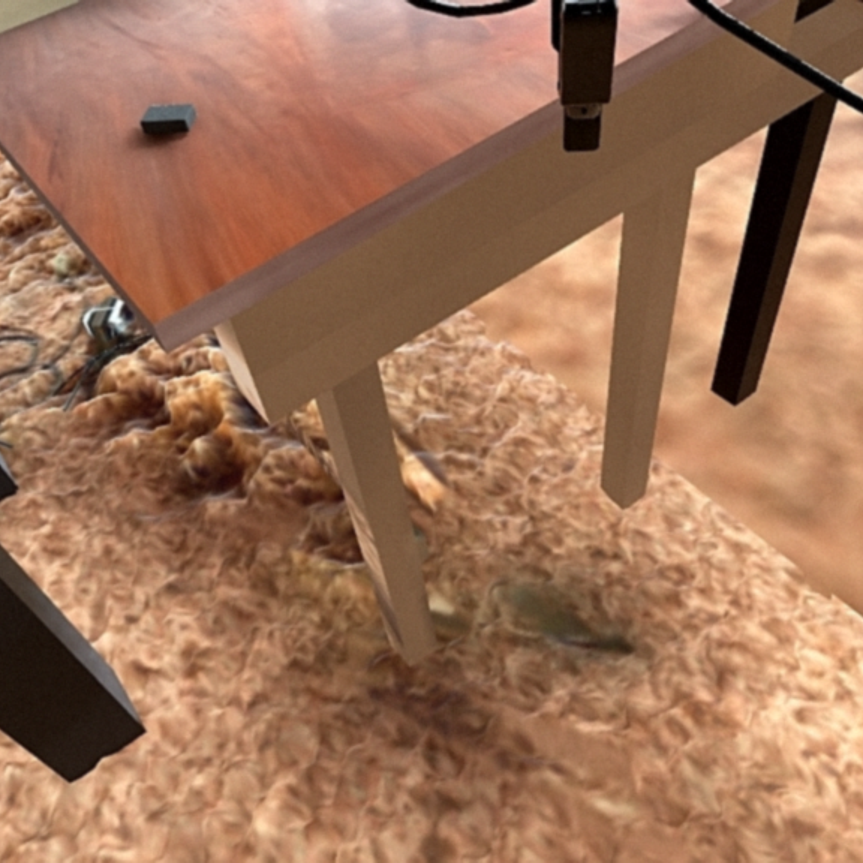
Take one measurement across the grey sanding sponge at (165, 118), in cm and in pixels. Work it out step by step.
Real size ≈ 4.5 cm
Endpoints: (142, 118), (196, 118)
Apparent size = 196 - 142 = 54 px
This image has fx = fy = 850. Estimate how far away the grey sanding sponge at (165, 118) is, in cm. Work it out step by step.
Depth = focal length * real size / apparent size = 850 * 4.5 / 54 = 70.8 cm
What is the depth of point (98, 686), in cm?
122.7
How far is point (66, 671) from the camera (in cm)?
116.7
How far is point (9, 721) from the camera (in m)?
1.156
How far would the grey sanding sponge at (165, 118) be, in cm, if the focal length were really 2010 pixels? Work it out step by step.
Depth = focal length * real size / apparent size = 2010 * 4.5 / 54 = 167.5 cm
